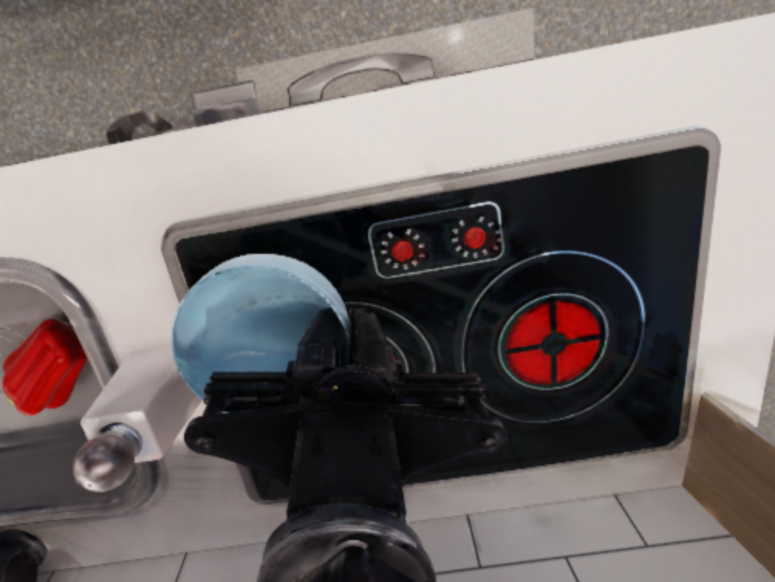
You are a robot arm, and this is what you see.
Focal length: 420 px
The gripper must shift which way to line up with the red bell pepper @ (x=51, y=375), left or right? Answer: From what I can see, left.
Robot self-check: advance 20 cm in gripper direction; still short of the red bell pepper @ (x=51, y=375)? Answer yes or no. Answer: no
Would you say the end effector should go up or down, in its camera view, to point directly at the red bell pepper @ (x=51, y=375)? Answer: Down, in the image.
